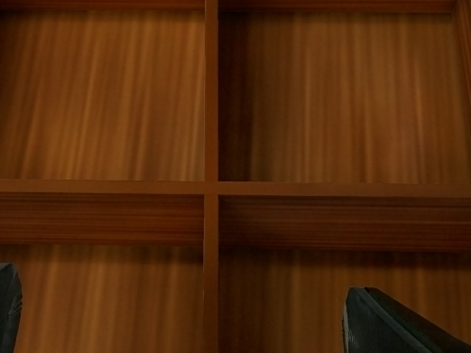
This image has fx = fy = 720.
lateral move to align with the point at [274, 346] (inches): right: 1.0
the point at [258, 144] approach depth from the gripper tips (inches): 3.2
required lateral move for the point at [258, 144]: right
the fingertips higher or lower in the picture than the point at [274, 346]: higher
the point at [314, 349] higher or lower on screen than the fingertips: lower
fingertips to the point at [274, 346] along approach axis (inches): 1.0
